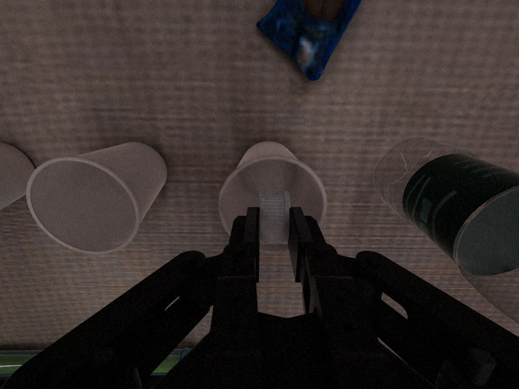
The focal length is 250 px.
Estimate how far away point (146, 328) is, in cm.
7.5
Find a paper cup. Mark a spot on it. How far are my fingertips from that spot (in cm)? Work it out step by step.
Where the fingertips would meet: pixel (274, 228), depth ≈ 14.0 cm
Paper cup: pixel (103, 195), depth ≈ 21.5 cm
Ahead = object depth - fingertip depth = 21.5 - 14.0 = 7.5 cm
Right of the fingertips ≈ -14.0 cm
Down from the fingertips ≈ -1.7 cm
Distance = sqrt(ahead^2 + right^2 + down^2) = sqrt(7.5^2 + (-14.0)^2 + (-1.7)^2) = 16.0 cm
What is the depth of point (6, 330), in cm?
31.9
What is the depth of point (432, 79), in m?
0.206
